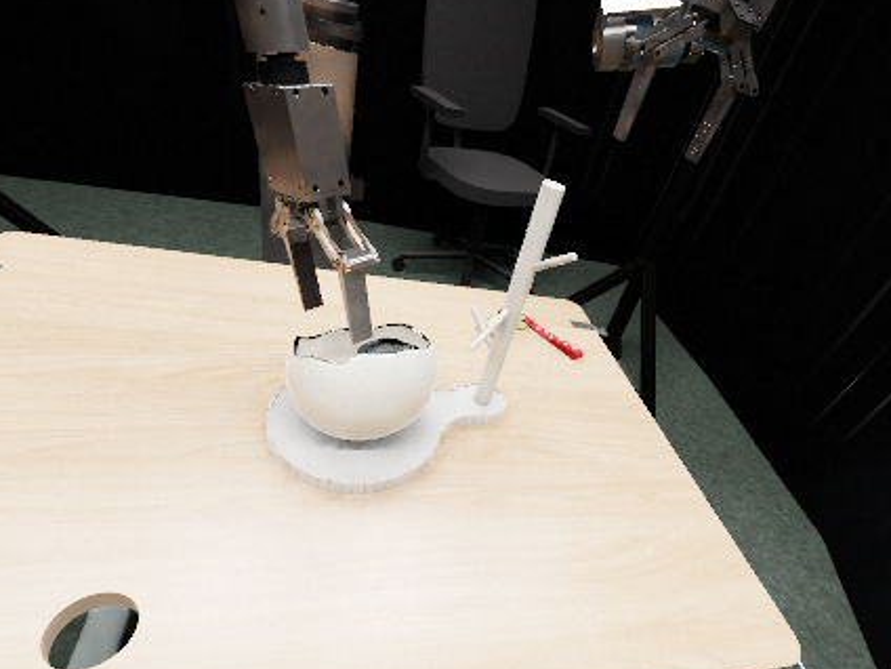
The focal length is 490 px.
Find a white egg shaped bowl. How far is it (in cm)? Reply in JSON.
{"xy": [373, 379], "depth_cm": 40.9}
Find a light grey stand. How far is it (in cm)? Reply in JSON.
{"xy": [465, 402], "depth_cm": 55.6}
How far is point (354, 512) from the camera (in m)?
0.428
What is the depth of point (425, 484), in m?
0.470
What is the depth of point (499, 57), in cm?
191.7
